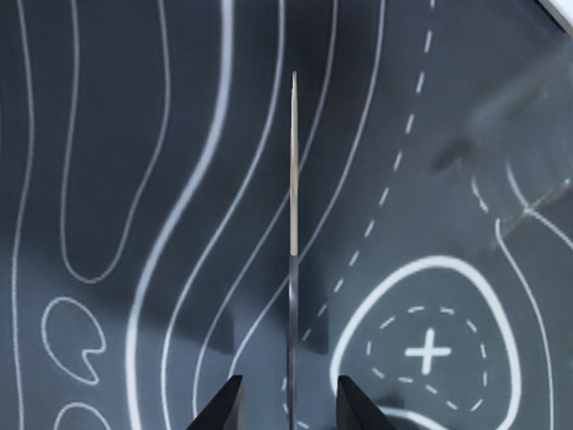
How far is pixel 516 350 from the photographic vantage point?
0.118m

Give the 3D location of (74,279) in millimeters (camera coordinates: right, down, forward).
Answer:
(-62, 19, 111)

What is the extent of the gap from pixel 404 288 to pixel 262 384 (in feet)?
0.181

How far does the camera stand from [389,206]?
4.09 inches

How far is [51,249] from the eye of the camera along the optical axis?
0.355 feet

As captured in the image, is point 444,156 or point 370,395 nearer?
point 444,156

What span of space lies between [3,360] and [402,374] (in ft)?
0.417

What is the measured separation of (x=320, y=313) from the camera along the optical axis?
0.114 m

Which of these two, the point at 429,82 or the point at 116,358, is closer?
the point at 429,82

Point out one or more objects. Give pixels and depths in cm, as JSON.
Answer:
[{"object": "thin rod", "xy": [292, 314], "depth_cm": 11.0}]

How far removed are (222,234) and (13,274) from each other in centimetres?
6.3

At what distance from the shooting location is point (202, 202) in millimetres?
104

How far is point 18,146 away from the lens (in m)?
0.099

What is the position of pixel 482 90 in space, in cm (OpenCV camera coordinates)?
(5.0, -3.2, 9.4)

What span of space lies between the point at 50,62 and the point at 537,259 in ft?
0.465

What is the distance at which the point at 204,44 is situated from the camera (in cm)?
9.2

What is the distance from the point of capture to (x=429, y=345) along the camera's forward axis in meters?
0.118
